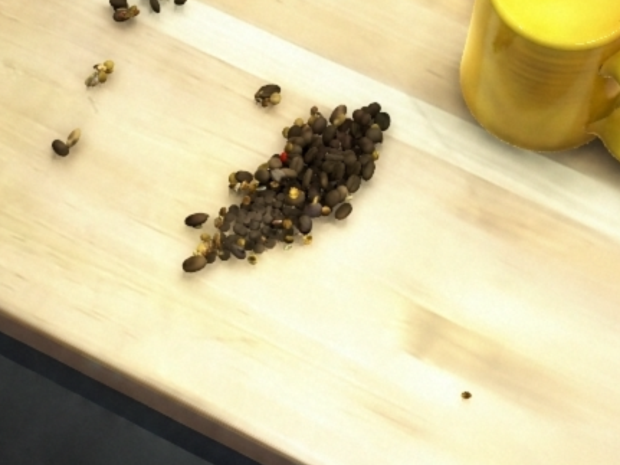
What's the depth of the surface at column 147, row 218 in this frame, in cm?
87.3
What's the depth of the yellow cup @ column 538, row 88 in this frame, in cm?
83.3
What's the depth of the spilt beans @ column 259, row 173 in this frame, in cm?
86.5
